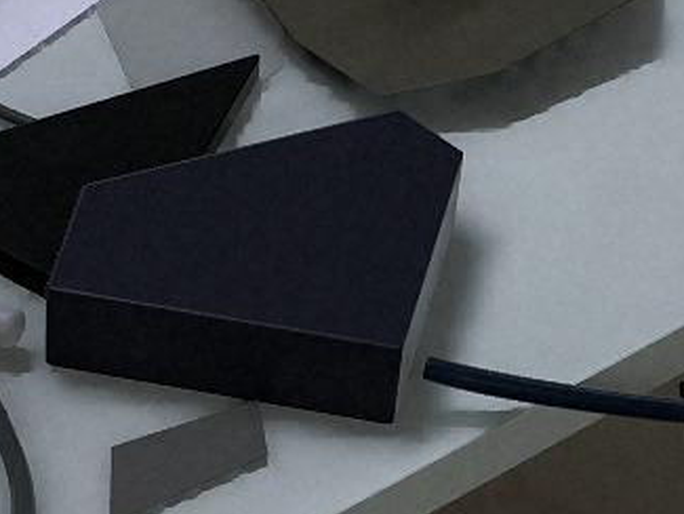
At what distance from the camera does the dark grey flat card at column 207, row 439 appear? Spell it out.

eighty-eight centimetres

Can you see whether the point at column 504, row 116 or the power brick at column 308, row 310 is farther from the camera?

the point at column 504, row 116

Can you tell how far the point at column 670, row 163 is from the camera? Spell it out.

one hundred one centimetres

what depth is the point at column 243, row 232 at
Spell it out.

ninety-one centimetres

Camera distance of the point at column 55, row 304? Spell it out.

eighty-eight centimetres

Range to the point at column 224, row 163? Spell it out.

ninety-three centimetres

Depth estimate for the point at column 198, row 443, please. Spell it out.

eighty-eight centimetres

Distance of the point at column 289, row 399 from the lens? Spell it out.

eighty-nine centimetres

